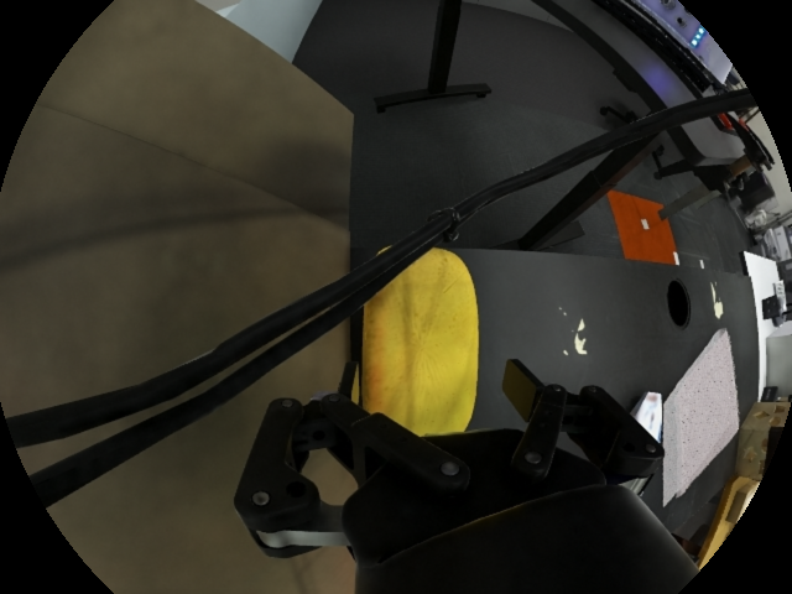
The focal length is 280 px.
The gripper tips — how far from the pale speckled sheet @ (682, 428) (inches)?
16.8 inches.
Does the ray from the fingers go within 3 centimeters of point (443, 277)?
No.
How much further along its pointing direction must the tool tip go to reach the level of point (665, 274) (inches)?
4.5 inches.
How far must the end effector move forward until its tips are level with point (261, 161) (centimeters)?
2.7 centimeters.
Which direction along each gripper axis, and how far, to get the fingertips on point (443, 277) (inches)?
0.4 inches to the right, 2.0 inches up, 1.2 inches forward.
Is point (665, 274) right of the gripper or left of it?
Right.
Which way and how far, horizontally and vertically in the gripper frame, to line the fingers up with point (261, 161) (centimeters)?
11.3 centimeters to the left, 13.4 centimeters up.
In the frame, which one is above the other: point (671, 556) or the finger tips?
The finger tips.
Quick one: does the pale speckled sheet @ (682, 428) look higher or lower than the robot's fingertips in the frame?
Lower.
